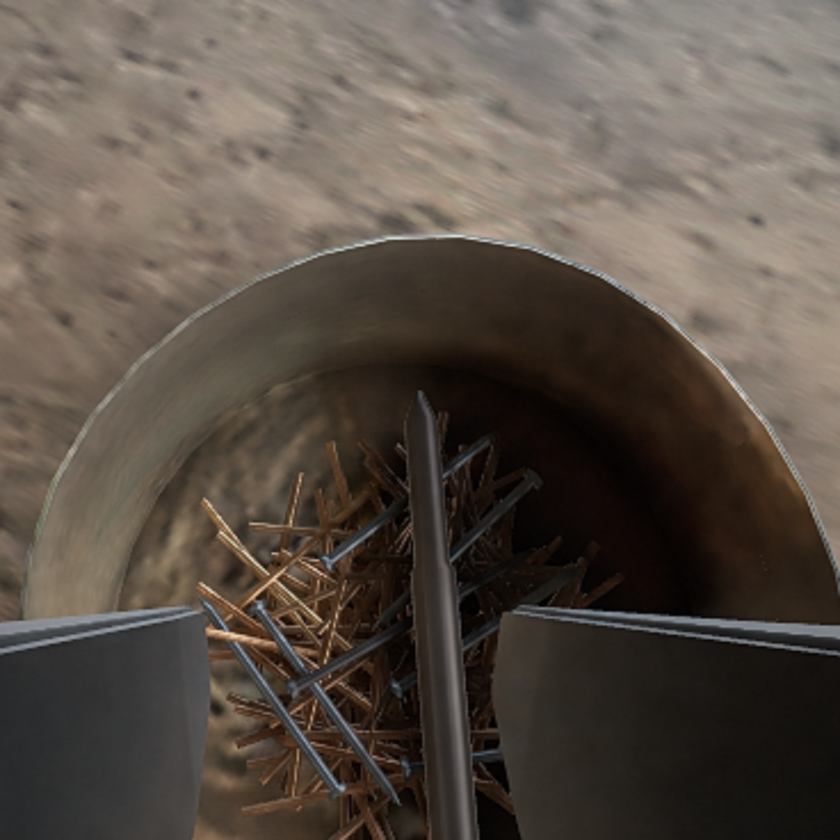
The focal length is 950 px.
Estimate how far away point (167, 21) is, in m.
0.216
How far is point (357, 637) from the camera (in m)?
0.169
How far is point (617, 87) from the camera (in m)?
0.209
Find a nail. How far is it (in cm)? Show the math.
Pixel: (300, 736)
Edges: (240, 643), (338, 794)
Span in pixels = sqrt((338 - 240)^2 + (794 - 643)^2) = 180 px
True span ≈ 2.9 cm
Distance from the camera = focal length * true span / span in pixels = 950 * 2.9 / 180 = 15.3 cm
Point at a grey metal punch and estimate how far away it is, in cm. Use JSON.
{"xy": [441, 731], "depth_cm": 15.0}
